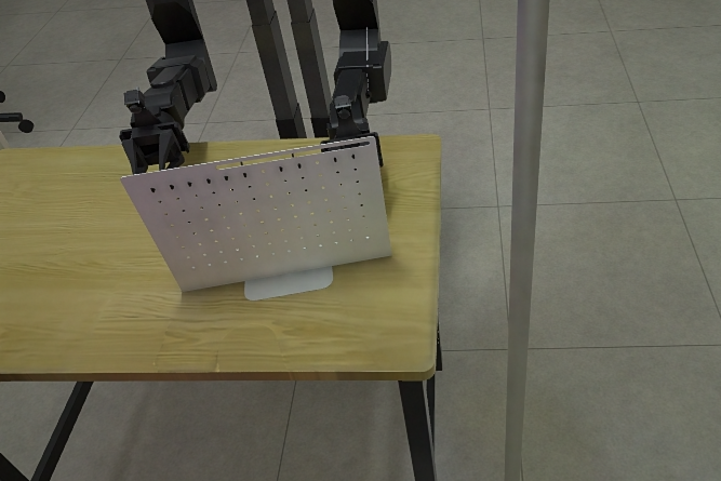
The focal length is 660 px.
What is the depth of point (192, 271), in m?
1.080
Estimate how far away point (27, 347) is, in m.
1.053
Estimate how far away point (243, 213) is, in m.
1.003
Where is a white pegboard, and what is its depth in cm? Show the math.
Pixel: (289, 257)
Edge pixels: (155, 244), (384, 206)
Size in pixels = √((384 - 155)² + (244 - 206)²) = 232 px
Actual size ≈ 35.6 cm
Depth = focal length × actual size / size in pixels = 660 × 35.6 / 232 = 101.3 cm
